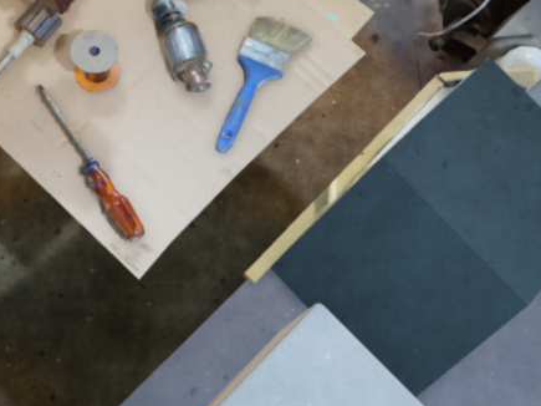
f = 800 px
Prompt: Where along the depth axis is the point at (425,189), counting from the camera?
[1] 688 mm
[2] 388 mm
Response: 1

Prompt: Distance from the grey motor rotor at (35,15) to the blue handled paint brush at (263,69)?
[1] 302 mm
[2] 153 mm
[3] 40 mm
[4] 78 mm
Response: 1

Prompt: Which sits further from the lens, the angular box at (476,237) or the grey motor rotor at (35,15)?
[1] the angular box
[2] the grey motor rotor
Response: 2

Prompt: How far off is the long armature at (193,46) from whoever took this picture?
[1] 1035 mm
[2] 221 mm
[3] 2241 mm
[4] 478 mm
Response: 1

Prompt: Distance of the point at (202,90) relative to the long armature at (193,46)?
[1] 200 mm
[2] 57 mm
[3] 107 mm
Response: 2

